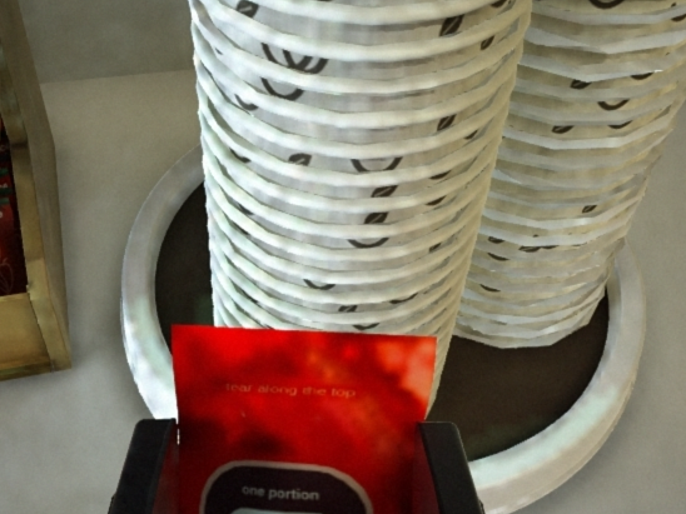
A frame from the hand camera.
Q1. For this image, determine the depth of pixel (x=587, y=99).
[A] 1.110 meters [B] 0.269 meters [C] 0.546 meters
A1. [B] 0.269 meters

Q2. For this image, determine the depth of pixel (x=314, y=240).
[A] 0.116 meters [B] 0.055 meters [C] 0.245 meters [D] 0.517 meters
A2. [C] 0.245 meters

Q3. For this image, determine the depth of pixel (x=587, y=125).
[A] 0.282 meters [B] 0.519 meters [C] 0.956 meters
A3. [A] 0.282 meters

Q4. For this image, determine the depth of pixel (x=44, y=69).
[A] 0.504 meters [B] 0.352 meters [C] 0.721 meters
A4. [A] 0.504 meters

